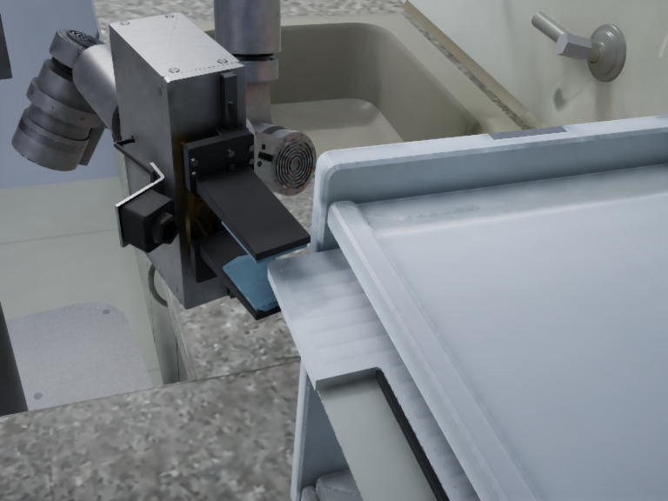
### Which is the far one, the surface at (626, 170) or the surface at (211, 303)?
surface at (211, 303)

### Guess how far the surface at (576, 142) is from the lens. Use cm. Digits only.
40.3

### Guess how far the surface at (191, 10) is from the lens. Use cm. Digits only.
139.1

